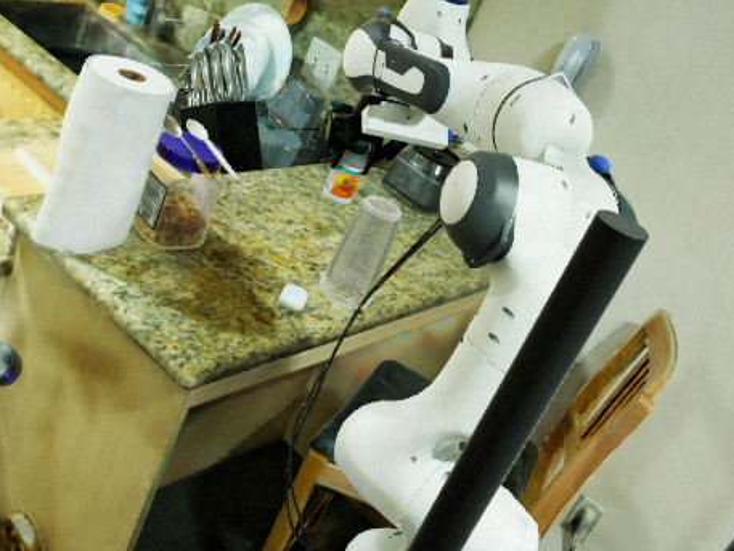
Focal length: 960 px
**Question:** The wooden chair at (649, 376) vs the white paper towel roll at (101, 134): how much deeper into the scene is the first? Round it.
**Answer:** 46 cm

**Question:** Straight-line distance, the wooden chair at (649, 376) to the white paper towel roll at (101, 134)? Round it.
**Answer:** 113 cm

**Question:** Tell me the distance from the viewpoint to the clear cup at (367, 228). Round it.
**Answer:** 166 cm

